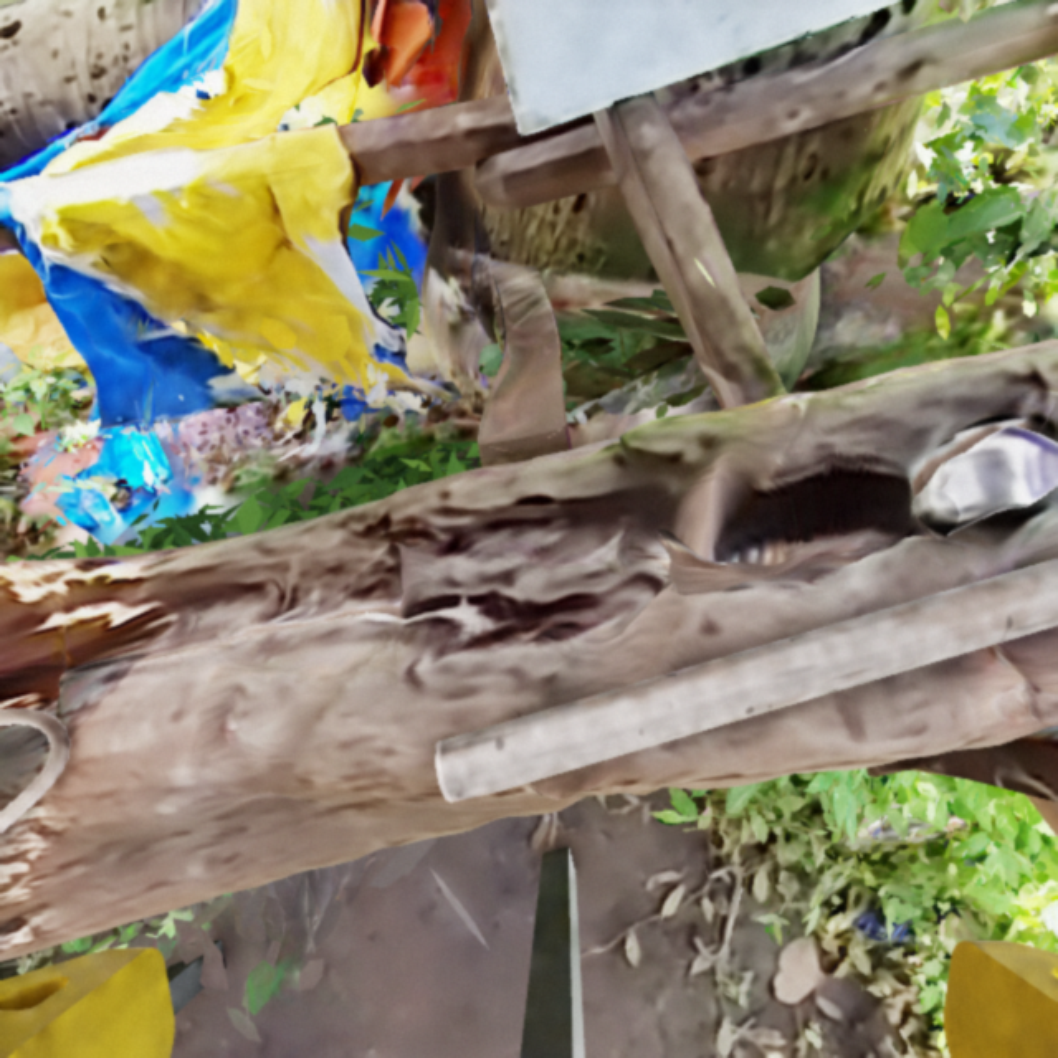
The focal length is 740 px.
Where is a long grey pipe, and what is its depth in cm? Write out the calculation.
Pixel: (662, 701)
Opposite edges: (742, 651), (760, 713)
Apparent size = √((760 - 742)² + (713 - 651)²) = 65 px
Real size ≈ 2.7 cm
Depth = focal length · real size / apparent size = 740 · 2.7 / 65 = 30.7 cm
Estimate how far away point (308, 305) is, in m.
0.867
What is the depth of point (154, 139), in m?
0.792
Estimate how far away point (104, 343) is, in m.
0.769
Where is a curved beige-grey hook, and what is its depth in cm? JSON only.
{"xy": [55, 736], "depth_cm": 34.9}
